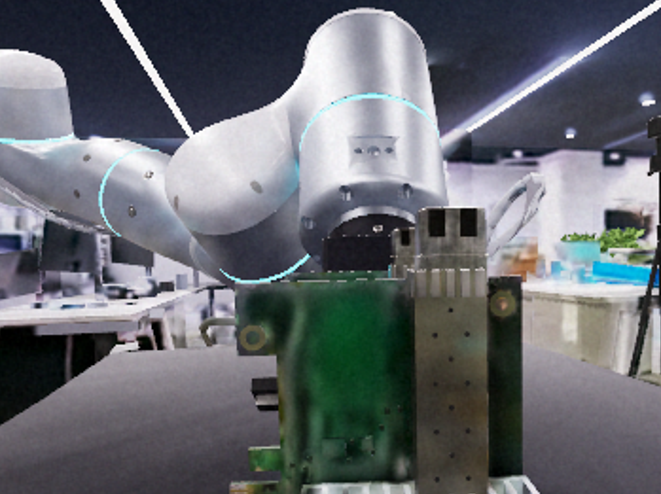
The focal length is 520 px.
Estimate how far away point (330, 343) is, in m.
0.114
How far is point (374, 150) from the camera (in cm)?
31.1
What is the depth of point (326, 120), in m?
0.330
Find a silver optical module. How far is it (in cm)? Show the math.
Position in the image: (444, 245)
Edges: (414, 244), (486, 244)
Apparent size = 486 - 414 = 72 px
Physical size ~ 1.4 cm
Distance from the camera = focal length * physical size / apparent size = 520 * 1.4 / 72 = 10.1 cm
